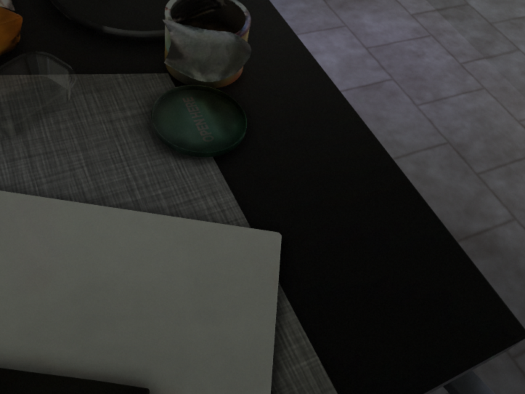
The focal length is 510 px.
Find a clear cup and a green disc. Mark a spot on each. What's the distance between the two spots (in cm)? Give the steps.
Clear cup: pixel (12, 112), depth ≈ 46.5 cm
Green disc: pixel (194, 129), depth ≈ 48.4 cm
Offset in the image plane ≈ 16.2 cm
Depth offset = 48.4 - 46.5 = 1.9 cm
Straight-line distance = √(offset in the image plane² + depth offset²) = √(16.2² + 1.9²) = 16.3 cm
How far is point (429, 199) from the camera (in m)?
1.459
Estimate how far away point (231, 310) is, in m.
0.376
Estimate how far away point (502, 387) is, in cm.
115.3
